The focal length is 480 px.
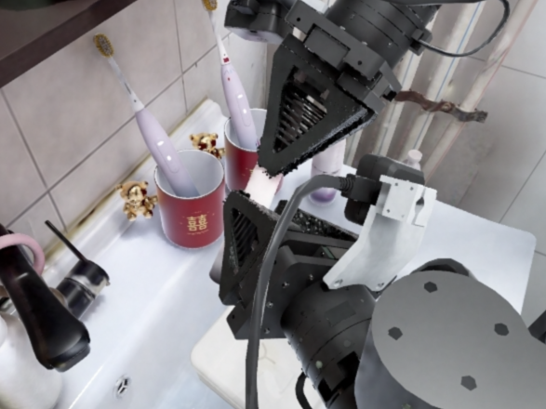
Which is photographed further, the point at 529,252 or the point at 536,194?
the point at 536,194

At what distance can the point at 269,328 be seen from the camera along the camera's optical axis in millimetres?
284

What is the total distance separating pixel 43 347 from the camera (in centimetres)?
31.4

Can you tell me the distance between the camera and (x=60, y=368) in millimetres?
310

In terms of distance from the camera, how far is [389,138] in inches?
31.53

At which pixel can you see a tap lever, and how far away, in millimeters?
[94, 273], 494 millimeters

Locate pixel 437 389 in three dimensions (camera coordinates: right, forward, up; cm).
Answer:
(5.5, 15.8, -6.2)

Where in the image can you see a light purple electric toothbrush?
(152, 139)

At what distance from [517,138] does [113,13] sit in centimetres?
67.0

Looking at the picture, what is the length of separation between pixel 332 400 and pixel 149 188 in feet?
1.513

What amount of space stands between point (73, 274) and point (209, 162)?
0.664 feet

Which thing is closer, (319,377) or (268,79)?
(319,377)

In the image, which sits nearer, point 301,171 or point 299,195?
point 299,195

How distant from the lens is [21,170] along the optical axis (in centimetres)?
46.2

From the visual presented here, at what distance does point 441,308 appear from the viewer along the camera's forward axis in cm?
18.0

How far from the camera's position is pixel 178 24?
60.4 cm

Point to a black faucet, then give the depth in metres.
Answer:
(12, 265), 0.348 metres

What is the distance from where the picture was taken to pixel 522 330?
17.3cm

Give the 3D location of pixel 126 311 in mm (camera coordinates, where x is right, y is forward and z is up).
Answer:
(-169, 543, -124)

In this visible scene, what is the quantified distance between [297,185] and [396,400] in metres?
0.525
